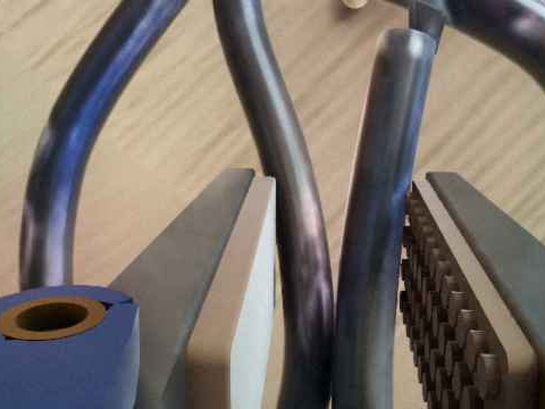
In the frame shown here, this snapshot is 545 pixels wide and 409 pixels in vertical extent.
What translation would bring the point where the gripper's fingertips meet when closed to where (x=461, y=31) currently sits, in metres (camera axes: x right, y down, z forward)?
(0.019, -0.032, 0.005)

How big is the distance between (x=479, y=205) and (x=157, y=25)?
0.178 ft

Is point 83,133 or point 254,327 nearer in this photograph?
point 254,327

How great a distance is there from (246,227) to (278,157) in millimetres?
25

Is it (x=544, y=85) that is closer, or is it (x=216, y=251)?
(x=216, y=251)

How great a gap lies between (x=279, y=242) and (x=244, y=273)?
0.123 feet

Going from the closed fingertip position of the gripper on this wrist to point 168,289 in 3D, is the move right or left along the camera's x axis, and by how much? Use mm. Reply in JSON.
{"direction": "left", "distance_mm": 18}

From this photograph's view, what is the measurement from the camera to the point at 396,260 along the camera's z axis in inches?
3.85

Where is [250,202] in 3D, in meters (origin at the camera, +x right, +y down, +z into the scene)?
(-0.003, 0.000, 0.086)

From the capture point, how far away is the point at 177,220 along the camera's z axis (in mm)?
76

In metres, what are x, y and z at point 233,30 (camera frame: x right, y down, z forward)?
(-0.006, -0.025, 0.101)

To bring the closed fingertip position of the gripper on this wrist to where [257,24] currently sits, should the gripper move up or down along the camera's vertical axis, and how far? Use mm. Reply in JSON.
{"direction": "up", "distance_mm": 32}

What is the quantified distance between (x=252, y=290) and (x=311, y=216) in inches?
1.36

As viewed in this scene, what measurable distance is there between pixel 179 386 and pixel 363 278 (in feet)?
0.170

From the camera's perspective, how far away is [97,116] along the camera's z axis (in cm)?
10.5

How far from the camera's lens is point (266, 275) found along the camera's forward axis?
8.4cm

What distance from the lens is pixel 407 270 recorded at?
0.312 ft

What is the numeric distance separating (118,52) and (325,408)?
0.058 metres

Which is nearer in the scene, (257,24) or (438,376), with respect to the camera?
(438,376)

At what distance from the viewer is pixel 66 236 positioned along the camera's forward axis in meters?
0.104

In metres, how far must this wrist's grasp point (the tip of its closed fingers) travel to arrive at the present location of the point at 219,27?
0.036

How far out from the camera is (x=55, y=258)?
10.2cm

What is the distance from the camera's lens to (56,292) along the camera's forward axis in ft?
0.146

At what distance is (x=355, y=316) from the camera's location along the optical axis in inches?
3.76

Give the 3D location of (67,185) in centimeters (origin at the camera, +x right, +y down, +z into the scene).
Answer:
(-2.9, -0.3, 10.3)
